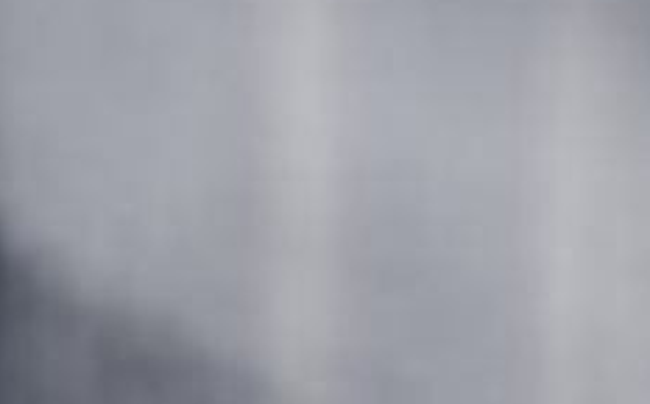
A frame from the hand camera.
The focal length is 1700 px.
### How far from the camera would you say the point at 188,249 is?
7.5 centimetres

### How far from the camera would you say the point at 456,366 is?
7.3 centimetres

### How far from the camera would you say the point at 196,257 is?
7.5 centimetres

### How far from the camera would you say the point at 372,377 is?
7.4 centimetres

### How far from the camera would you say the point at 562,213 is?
7.2 centimetres

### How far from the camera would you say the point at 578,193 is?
7.2 centimetres

